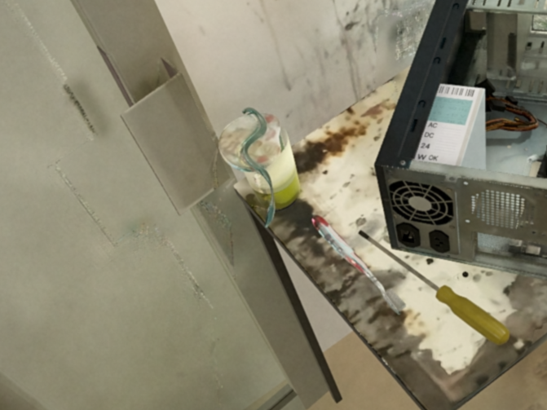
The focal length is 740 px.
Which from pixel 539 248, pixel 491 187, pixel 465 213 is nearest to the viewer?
pixel 491 187

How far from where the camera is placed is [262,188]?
963 millimetres

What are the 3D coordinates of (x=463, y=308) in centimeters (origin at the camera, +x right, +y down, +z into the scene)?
(21.5, 11.7, 83.4)

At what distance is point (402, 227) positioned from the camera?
0.878 metres

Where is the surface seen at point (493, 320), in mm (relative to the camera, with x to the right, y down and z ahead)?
(244, 128, 817)

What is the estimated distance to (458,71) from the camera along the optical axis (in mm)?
1066

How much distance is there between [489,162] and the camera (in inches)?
37.83

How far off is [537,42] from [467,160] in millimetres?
336

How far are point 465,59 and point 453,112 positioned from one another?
281 millimetres

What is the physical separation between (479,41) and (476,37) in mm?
22

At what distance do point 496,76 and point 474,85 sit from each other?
0.107 feet

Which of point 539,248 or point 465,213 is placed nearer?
point 465,213

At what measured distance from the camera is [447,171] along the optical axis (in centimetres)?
76.3

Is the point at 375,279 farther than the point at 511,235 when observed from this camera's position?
Yes

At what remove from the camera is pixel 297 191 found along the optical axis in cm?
99.8

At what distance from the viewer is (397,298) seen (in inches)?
34.52

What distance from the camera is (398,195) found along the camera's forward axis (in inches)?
34.23
